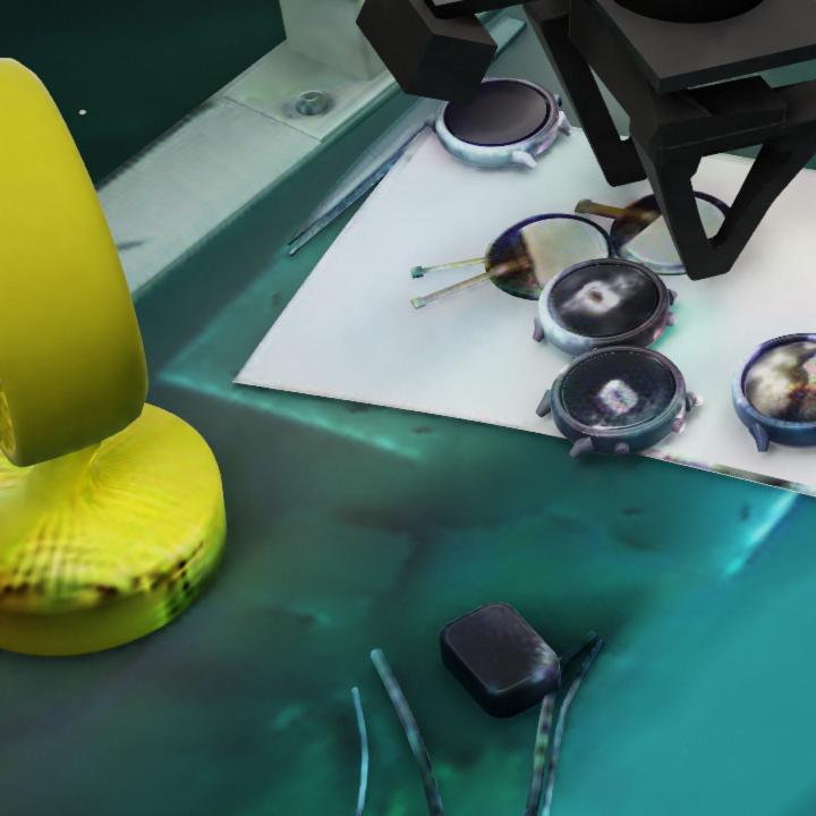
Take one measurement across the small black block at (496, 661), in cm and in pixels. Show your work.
Real span ≈ 2.7 cm
Edges: (465, 689), (533, 629)
Apparent span = √((533 − 465)² + (689 − 629)²) = 91 px
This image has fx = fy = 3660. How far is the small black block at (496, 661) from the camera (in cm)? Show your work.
Distance = focal length × real span ÷ apparent span = 3660 × 2.7 ÷ 91 = 108.6 cm
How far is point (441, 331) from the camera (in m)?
1.219
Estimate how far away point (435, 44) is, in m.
1.122
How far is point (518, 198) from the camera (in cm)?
126.7
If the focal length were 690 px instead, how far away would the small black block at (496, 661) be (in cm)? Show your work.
Distance = focal length × real span ÷ apparent span = 690 × 2.7 ÷ 91 = 20.5 cm
